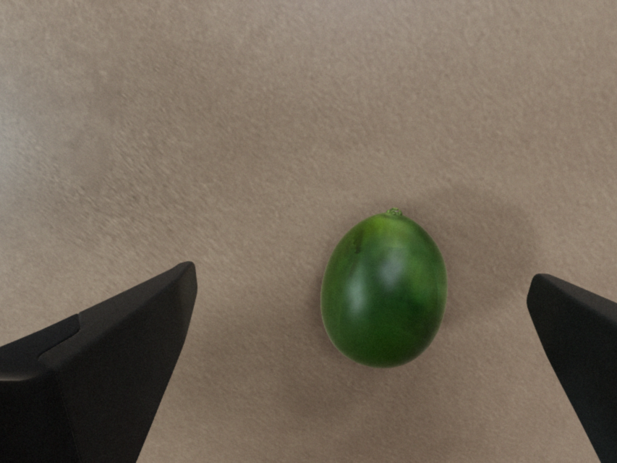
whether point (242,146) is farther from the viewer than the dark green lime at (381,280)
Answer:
yes
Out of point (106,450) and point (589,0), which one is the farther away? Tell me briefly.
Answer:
Point (589,0), by depth.
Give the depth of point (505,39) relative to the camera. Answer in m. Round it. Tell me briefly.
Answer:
Depth: 0.19 m.
